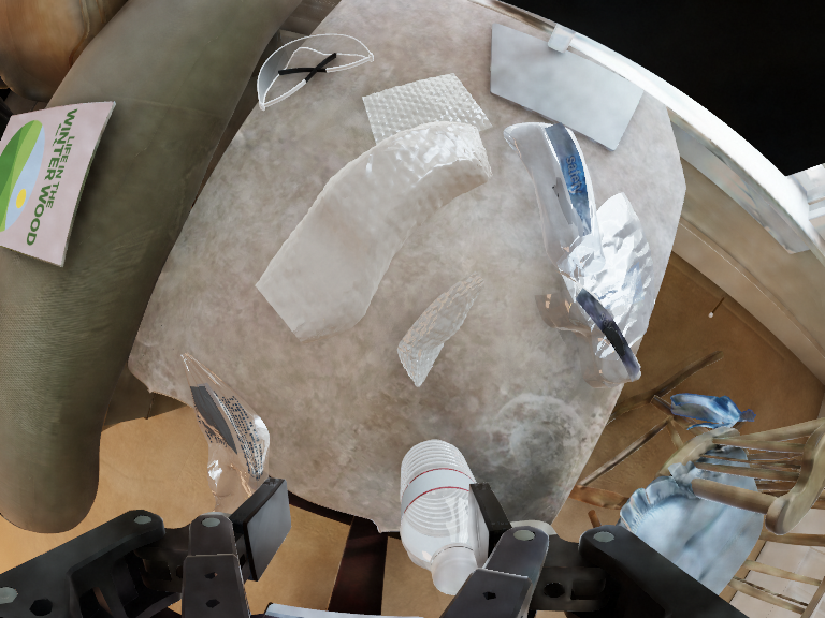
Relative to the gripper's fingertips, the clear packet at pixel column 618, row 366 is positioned 21 cm right, 3 cm up and 20 cm forward.
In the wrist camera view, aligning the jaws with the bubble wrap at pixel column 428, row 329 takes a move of 3 cm right and 6 cm up.
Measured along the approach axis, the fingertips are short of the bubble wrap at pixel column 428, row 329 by 21 cm.
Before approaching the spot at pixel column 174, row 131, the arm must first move 22 cm left and 26 cm up.
